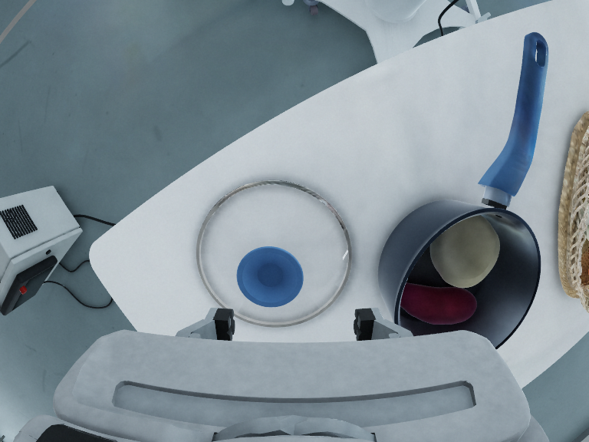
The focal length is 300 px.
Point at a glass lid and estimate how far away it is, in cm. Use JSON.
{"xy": [296, 262], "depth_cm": 26.2}
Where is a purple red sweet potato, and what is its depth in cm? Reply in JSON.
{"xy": [451, 308], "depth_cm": 29.0}
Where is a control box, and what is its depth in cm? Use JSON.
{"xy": [44, 223], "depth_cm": 86.2}
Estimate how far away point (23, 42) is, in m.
0.857
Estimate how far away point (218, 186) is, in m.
0.301
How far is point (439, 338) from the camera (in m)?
0.127
